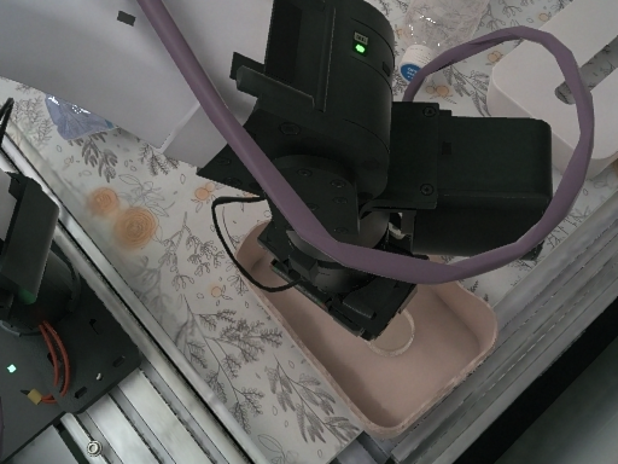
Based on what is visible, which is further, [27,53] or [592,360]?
[592,360]

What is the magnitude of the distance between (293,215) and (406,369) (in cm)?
34.2

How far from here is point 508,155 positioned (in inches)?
11.18

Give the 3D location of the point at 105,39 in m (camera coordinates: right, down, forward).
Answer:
(-0.061, -0.058, 0.201)

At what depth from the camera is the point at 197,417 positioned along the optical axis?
0.513 m

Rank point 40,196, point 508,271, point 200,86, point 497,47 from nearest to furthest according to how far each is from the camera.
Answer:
point 200,86
point 40,196
point 508,271
point 497,47

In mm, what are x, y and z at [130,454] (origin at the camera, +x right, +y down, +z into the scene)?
(-134, 168, 505)

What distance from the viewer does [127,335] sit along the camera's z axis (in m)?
0.526

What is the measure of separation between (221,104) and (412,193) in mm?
108

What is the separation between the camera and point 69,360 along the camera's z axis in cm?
52.1

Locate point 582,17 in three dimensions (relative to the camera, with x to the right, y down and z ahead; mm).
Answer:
(241, -189, 590)

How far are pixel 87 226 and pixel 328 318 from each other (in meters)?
0.228

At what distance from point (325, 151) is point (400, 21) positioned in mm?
463

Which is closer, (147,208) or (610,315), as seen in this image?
(147,208)

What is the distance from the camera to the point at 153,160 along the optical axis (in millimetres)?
609

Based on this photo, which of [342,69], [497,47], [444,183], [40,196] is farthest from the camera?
[497,47]

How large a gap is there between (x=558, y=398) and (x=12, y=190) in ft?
3.412

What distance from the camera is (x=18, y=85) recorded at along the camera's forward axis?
65.4 cm

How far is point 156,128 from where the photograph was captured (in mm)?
234

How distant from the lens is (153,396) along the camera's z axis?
0.522 m

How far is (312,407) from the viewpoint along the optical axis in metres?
0.510

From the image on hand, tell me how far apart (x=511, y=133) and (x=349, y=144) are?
0.312 ft
